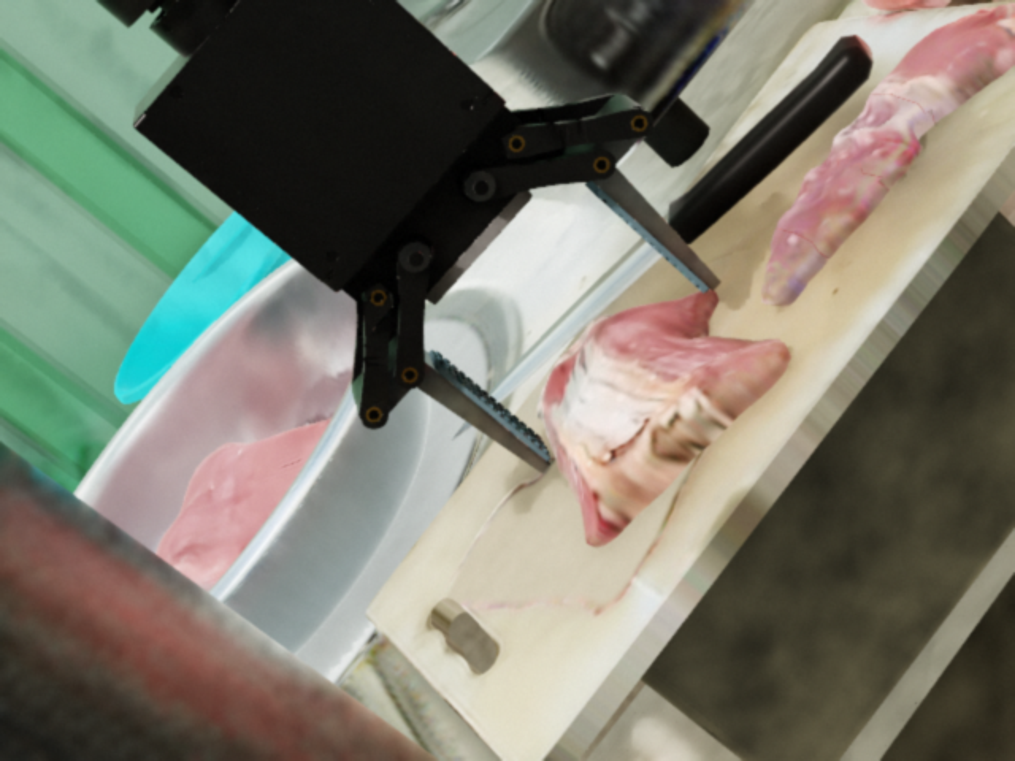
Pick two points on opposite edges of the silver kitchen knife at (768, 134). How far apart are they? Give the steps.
Real size: about 1.9 cm
Edge pixels: (757, 123), (788, 155)
Apparent size = sqrt((788 - 757)^2 + (155 - 123)^2) = 45 px
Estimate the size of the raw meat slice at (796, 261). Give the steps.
Real size: about 2.6 cm
Edge pixels: (785, 307), (803, 237)
Apparent size = sqrt((803 - 785)^2 + (307 - 237)^2) = 72 px
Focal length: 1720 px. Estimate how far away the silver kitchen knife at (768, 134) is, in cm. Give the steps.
Depth = focal length * real size / apparent size = 1720 * 1.9 / 45 = 72.6 cm
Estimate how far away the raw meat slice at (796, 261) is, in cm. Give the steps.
Depth = focal length * real size / apparent size = 1720 * 2.6 / 72 = 62.1 cm
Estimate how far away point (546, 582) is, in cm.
64.0
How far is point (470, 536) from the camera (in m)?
0.72
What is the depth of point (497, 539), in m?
0.70
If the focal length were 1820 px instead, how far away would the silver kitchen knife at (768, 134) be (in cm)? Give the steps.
Depth = focal length * real size / apparent size = 1820 * 1.9 / 45 = 76.8 cm
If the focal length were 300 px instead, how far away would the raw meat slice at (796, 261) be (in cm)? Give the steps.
Depth = focal length * real size / apparent size = 300 * 2.6 / 72 = 10.8 cm
